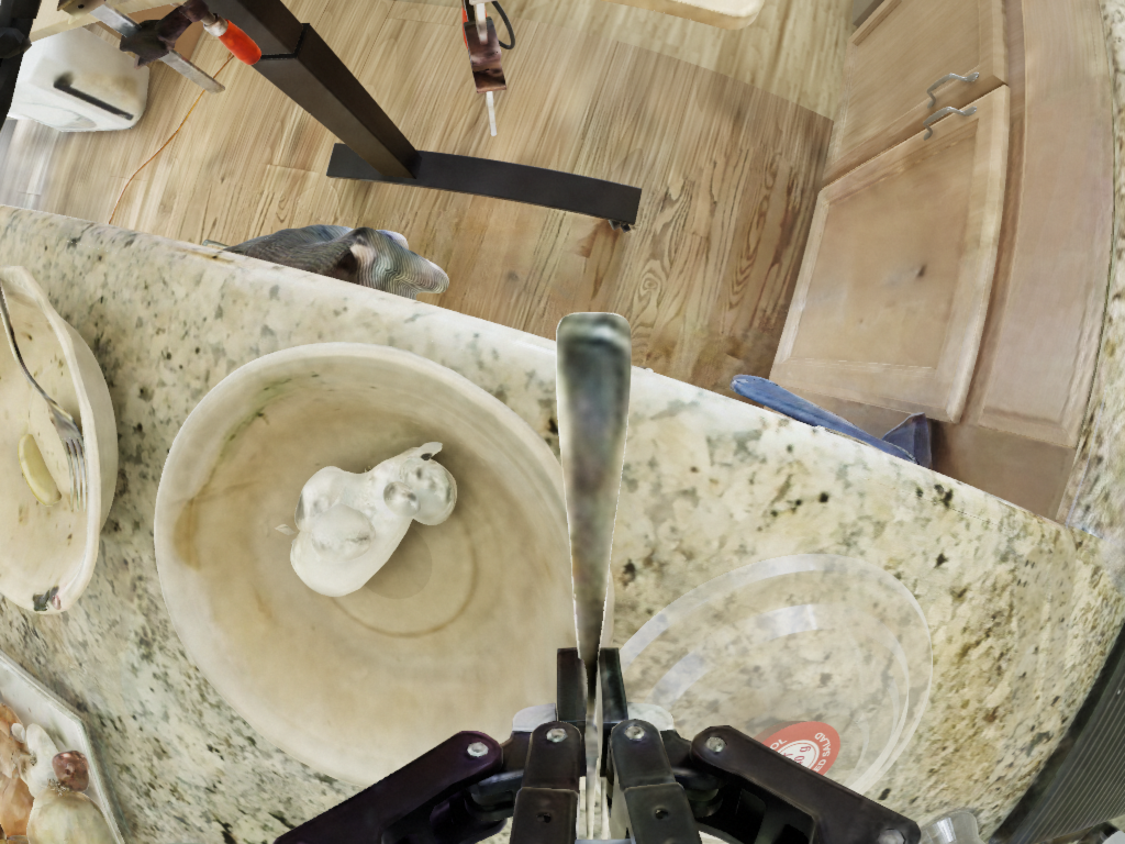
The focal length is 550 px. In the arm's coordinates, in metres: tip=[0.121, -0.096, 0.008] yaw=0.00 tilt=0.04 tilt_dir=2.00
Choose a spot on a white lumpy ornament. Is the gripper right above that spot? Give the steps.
White lumpy ornament: pixel (421, 490)
Going straight down, the gripper lands at: (584, 615)
Offset right in the picture ≈ -0.067 m
Offset up in the picture ≈ 0.043 m
Picture right, in the arm's axes = (cos(yaw), sin(yaw)) = (cos(0.00), sin(0.00)) = (1.000, 0.000)
Picture up, in the arm's axes = (-sin(yaw), cos(yaw)) = (0.000, 1.000)
Move = offset right × picture right + offset up × picture up = -0.067 × (1.000, 0.000) + 0.043 × (0.000, 1.000) = (-0.067, 0.043) m
Goal = tip + move = (0.121, -0.096) + (-0.067, 0.043) = (0.054, -0.053) m
Distance to move = √((-0.067)² + 0.043²) = 0.080 m
Lined up (within 0.02 m)? 0.080 ≥ 0.02, so no
